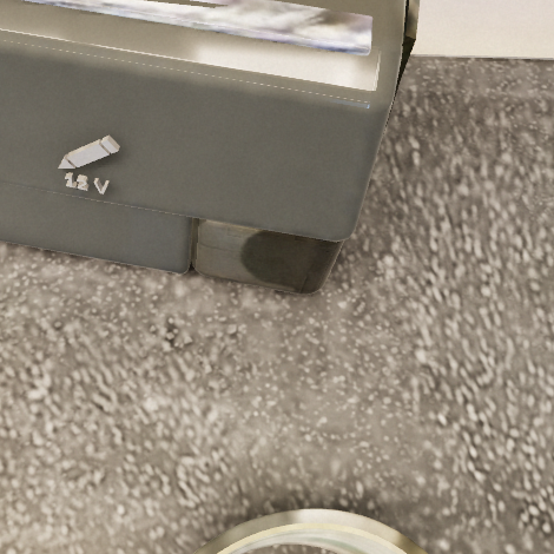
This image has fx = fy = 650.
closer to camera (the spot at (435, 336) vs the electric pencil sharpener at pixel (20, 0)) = the electric pencil sharpener at pixel (20, 0)
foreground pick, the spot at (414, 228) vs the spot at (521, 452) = the spot at (521, 452)
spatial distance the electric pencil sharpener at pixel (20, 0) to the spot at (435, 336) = 17.1 centimetres
